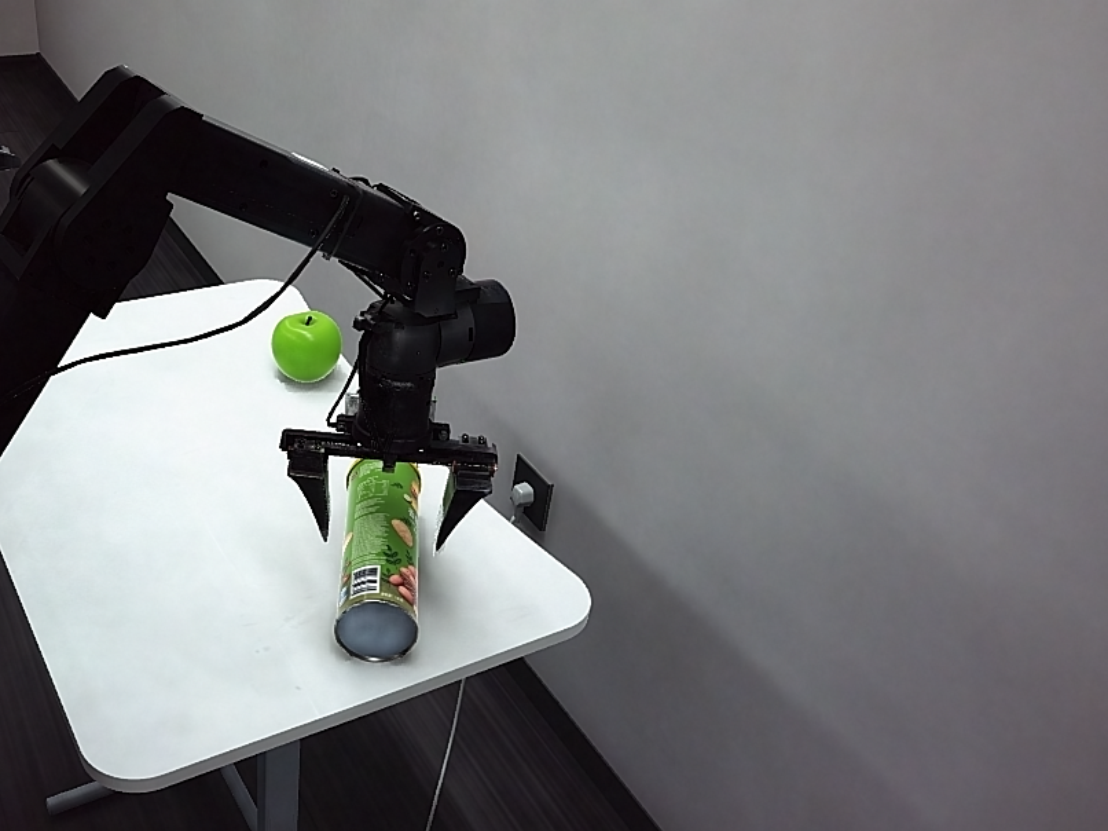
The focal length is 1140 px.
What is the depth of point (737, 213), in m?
1.195
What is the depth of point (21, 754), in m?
1.656
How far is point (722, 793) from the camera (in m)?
1.421
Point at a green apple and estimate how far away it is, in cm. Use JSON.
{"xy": [301, 348], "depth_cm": 125.6}
